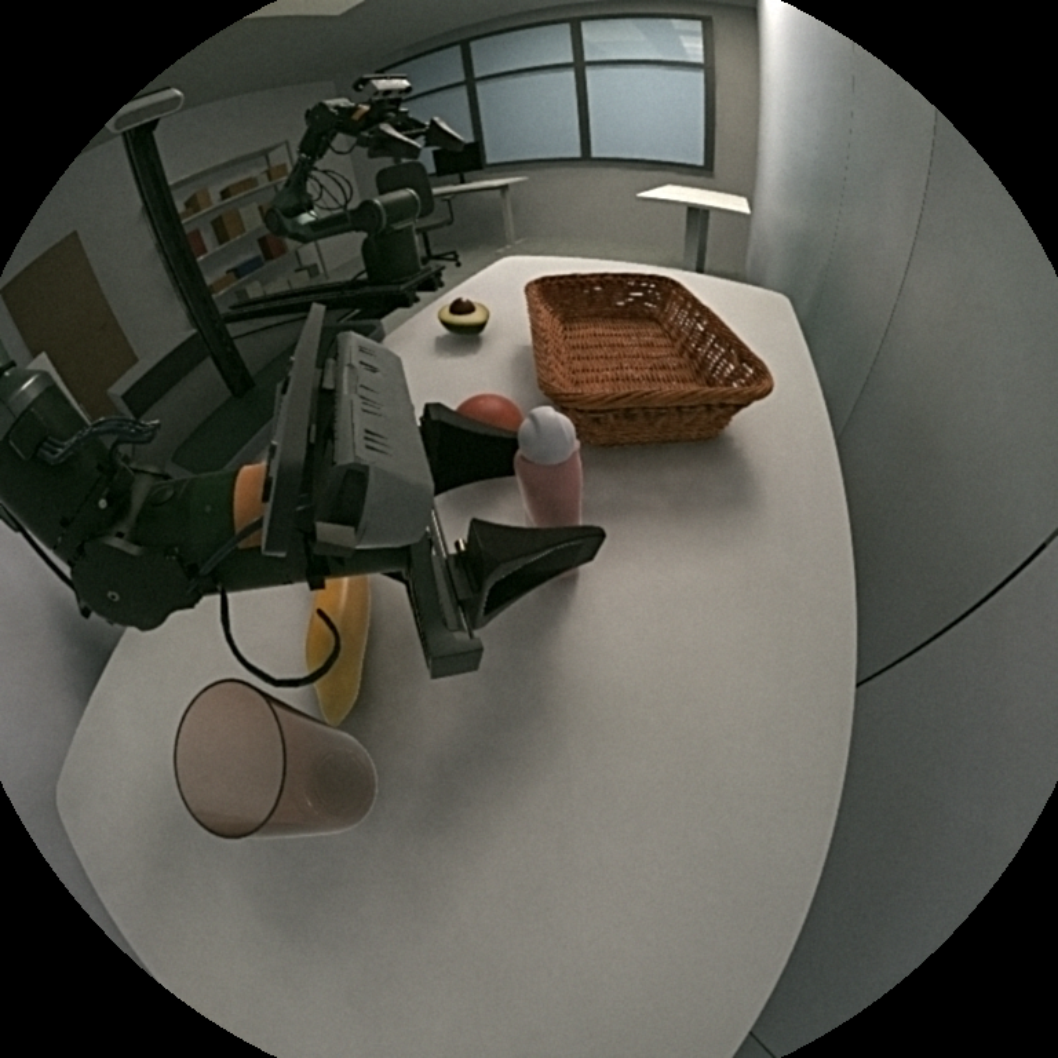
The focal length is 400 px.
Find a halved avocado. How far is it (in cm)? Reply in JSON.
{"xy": [466, 314], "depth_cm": 46.6}
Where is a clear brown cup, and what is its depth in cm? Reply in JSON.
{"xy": [261, 781], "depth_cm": 15.5}
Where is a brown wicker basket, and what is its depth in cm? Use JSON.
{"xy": [708, 397], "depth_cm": 25.9}
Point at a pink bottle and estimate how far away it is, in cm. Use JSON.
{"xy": [544, 441], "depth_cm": 17.7}
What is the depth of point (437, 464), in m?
0.22
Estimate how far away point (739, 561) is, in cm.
25.7
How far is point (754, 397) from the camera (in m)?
0.26
